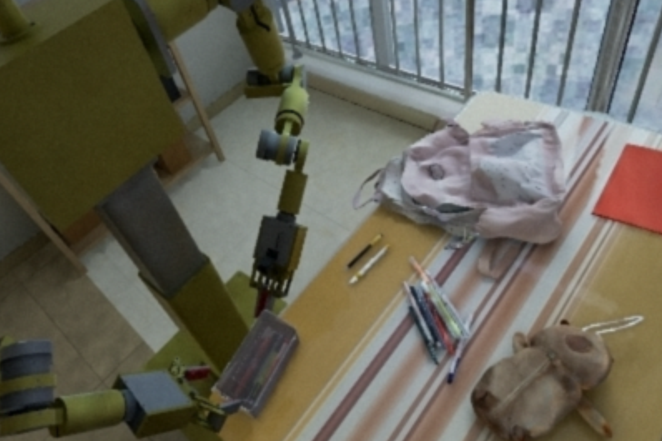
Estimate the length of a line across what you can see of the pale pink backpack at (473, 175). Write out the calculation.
Actual size ~ 39.5 cm
Opposite edges: (413, 144), (561, 222)
Apparent size = sqrt((561 - 413)**2 + (222 - 144)**2) = 167 px
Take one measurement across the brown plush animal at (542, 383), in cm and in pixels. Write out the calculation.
Actual size ~ 17.9 cm
Opposite edges: (538, 331), (546, 434)
Apparent size = sqrt((546 - 538)**2 + (434 - 331)**2) = 103 px
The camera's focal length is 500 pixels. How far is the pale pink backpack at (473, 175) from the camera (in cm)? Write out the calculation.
Depth = focal length * actual size / apparent size = 500 * 39.5 / 167 = 118.3 cm
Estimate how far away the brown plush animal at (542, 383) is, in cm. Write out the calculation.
Depth = focal length * actual size / apparent size = 500 * 17.9 / 103 = 86.9 cm
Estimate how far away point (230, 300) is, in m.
1.312
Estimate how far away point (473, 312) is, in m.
1.018
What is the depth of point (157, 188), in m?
1.011
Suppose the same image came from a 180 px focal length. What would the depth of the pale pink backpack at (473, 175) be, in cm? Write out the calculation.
Depth = focal length * actual size / apparent size = 180 * 39.5 / 167 = 42.6 cm
